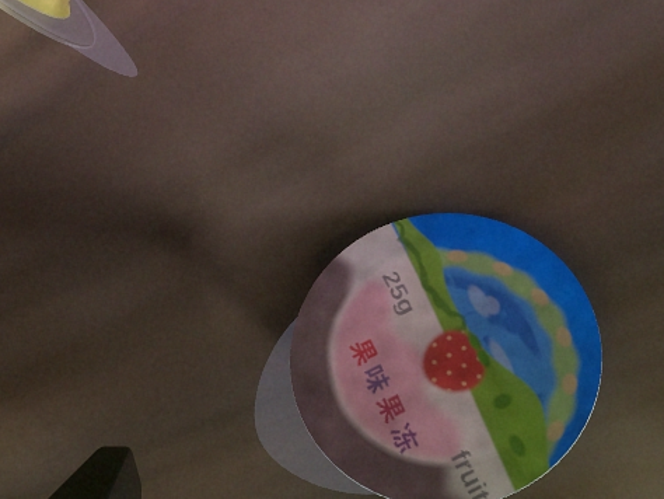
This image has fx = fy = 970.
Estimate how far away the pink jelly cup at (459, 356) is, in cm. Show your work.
Actual size ≈ 5.3 cm
Edges: (270, 356), (602, 356)
Size in pixels = 602 − 270 = 332 px
Distance from the camera = focal length × actual size ÷ size in pixels = 970 × 5.3 ÷ 332 = 15.5 cm
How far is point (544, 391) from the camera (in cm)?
15.0
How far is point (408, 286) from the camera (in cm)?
16.0
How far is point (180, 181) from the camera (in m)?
0.17
